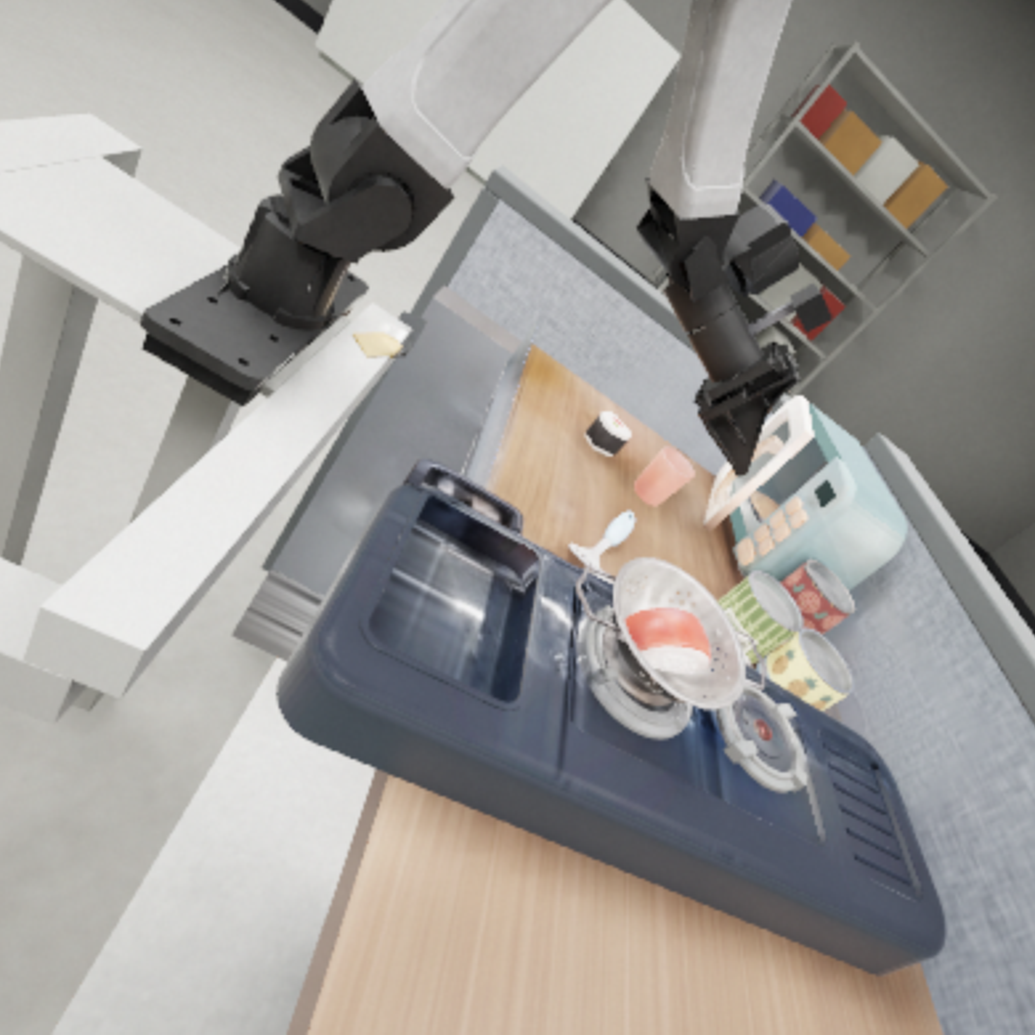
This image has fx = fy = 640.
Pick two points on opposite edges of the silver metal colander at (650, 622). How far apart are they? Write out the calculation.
True size ≈ 10.0 cm
Opposite edges: (603, 570), (726, 707)
Size in pixels = sqrt((726 - 603)^2 + (707 - 570)^2) = 184 px
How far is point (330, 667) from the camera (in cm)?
26.4
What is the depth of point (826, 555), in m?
0.625
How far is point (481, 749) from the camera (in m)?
0.284
